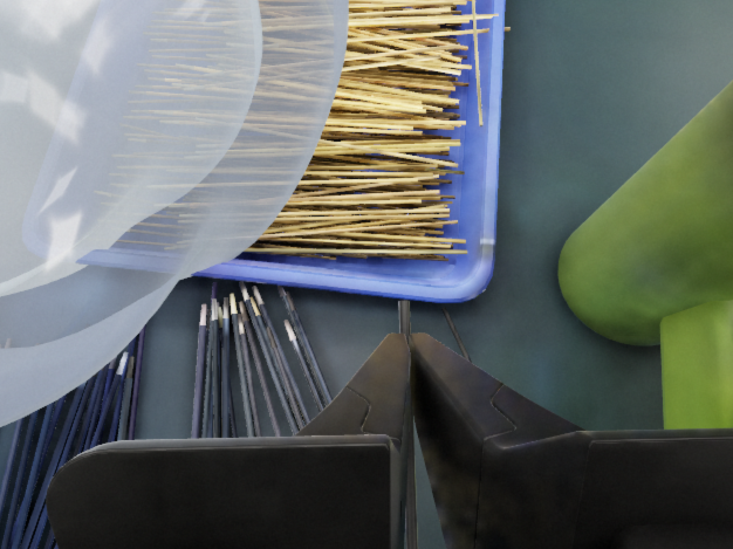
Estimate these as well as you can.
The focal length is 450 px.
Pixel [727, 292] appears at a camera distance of 5 inches.
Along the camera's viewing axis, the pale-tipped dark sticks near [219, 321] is 9 inches out.
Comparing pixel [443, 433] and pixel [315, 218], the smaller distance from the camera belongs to pixel [443, 433].
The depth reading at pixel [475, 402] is 3 inches.
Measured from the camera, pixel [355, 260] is 9 inches away.
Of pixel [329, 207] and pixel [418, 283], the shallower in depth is pixel [418, 283].
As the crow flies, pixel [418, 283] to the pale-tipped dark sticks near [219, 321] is 4 inches.
